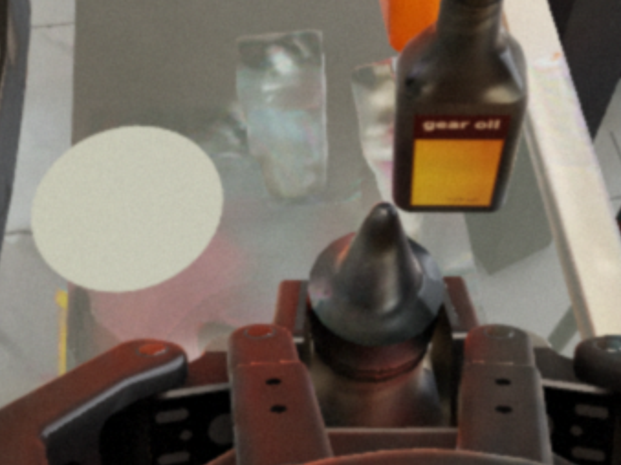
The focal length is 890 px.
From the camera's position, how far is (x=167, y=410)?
151 mm

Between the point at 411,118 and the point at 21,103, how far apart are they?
0.26 metres

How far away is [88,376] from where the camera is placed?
0.14 meters

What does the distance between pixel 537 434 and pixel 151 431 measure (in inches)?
2.67

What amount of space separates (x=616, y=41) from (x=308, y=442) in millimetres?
1075

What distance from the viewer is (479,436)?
113mm

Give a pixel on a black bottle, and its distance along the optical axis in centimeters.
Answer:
(475, 86), 36.3 centimeters

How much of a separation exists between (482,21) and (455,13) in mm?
11

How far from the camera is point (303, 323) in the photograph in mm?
174

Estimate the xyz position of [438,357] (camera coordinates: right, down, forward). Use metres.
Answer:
(0.028, 0.027, 0.190)

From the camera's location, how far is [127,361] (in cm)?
15.1

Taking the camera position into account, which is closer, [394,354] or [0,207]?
[0,207]

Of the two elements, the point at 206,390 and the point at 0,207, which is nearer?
the point at 0,207

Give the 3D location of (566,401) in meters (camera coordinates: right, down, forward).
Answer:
(0.044, 0.029, 0.150)

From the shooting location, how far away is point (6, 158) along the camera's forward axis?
0.442 ft

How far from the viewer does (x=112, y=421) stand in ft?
0.52

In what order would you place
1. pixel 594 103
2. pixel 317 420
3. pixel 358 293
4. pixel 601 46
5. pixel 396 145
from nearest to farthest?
pixel 317 420 < pixel 358 293 < pixel 396 145 < pixel 601 46 < pixel 594 103

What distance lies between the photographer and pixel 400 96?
37.8 cm
